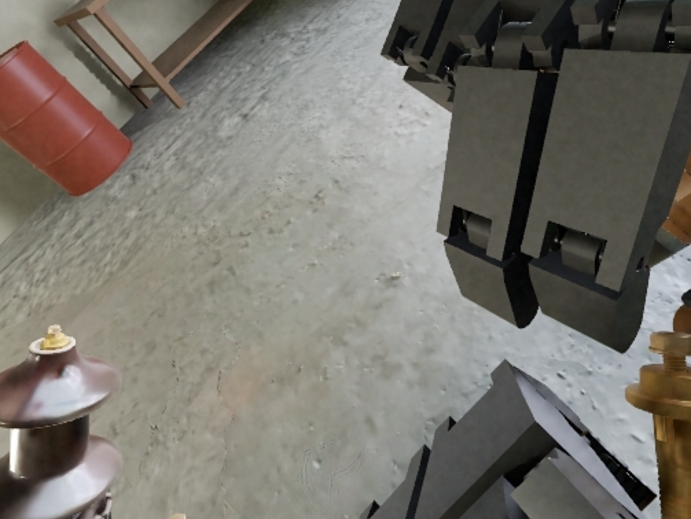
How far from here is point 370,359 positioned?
131.6 centimetres

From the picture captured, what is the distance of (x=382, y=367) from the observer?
1.283 m

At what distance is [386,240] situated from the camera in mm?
1547

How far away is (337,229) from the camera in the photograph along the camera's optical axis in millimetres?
1698

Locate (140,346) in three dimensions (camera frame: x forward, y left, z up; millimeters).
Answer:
(1843, 806, -334)

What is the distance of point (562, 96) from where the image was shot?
0.101 metres

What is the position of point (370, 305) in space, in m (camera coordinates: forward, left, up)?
(1.424, -0.079, -0.136)

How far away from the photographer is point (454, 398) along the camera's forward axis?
1.141m

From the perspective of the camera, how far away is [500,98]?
114mm

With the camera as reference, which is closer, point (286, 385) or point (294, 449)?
point (294, 449)

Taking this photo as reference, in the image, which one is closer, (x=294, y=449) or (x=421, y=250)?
(x=294, y=449)

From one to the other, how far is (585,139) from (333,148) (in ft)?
6.522

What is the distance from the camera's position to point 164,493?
1.392m

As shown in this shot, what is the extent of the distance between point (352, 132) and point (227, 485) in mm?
1442

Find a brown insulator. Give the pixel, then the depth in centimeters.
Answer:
(35,510), 48.0 centimeters

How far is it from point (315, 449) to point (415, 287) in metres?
0.521

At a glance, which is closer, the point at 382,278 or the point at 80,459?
the point at 80,459

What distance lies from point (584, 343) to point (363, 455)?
0.592 meters
